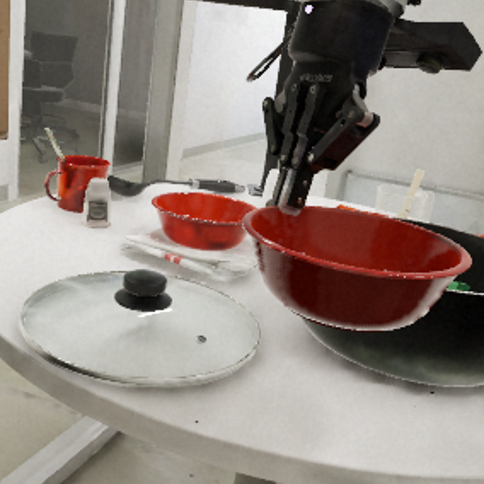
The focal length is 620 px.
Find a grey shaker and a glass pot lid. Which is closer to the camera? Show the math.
Grey shaker: at (99, 218), depth: about 94.4 cm
Glass pot lid: at (200, 329), depth: about 60.2 cm
Comparison: 60.2 < 94.4
Answer: glass pot lid
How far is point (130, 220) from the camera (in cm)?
100.7
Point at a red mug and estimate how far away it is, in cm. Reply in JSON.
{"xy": [80, 176], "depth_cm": 99.4}
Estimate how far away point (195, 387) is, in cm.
54.7
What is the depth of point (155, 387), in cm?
53.6
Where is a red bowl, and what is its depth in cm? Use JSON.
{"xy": [334, 247], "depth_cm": 52.8}
